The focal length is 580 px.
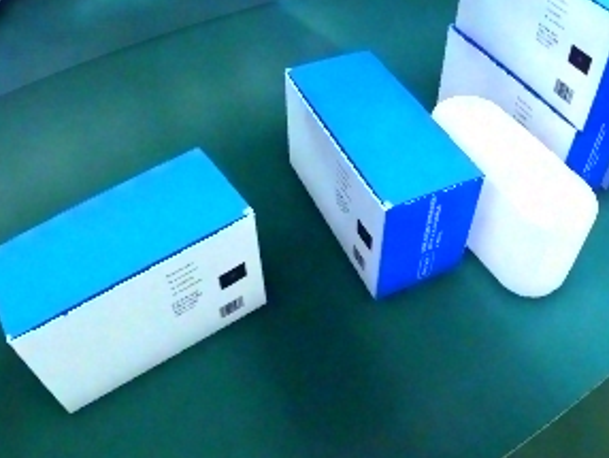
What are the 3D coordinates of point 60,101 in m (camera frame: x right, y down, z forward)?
(-0.298, -0.155, 0.657)

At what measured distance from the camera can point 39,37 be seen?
0.77 meters

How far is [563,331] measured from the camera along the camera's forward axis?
1.425ft

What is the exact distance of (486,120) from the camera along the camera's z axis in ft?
1.53

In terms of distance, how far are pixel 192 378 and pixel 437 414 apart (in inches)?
7.16

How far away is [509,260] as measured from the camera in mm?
441

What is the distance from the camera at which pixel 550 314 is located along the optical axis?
44.6 centimetres

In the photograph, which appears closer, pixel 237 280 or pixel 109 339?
pixel 109 339

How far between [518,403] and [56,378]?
0.33 m

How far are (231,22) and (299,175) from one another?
1.062 feet

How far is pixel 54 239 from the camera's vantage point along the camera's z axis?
371 mm

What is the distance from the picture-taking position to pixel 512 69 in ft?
1.59

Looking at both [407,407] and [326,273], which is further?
[326,273]

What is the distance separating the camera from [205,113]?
0.62m

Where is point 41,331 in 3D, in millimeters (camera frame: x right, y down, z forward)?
(-162, 62, 329)

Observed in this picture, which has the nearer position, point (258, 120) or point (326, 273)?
point (326, 273)

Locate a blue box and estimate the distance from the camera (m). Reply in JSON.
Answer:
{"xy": [390, 209], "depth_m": 0.382}

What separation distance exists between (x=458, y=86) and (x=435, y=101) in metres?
0.07
